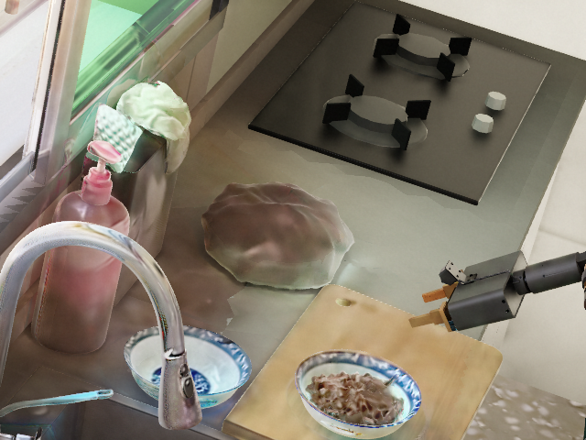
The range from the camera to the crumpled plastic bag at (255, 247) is 3.0 meters.
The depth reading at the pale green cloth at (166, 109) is 2.9 meters.
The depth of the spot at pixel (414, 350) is 2.9 meters.
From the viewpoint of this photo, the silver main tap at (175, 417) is 2.3 meters away.
